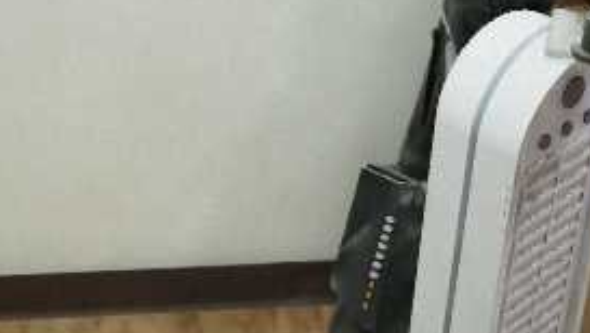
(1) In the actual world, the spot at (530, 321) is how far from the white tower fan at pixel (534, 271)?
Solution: 8 centimeters
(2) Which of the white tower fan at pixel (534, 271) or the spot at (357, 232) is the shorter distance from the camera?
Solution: the white tower fan at pixel (534, 271)
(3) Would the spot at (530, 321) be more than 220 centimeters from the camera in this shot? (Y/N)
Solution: N
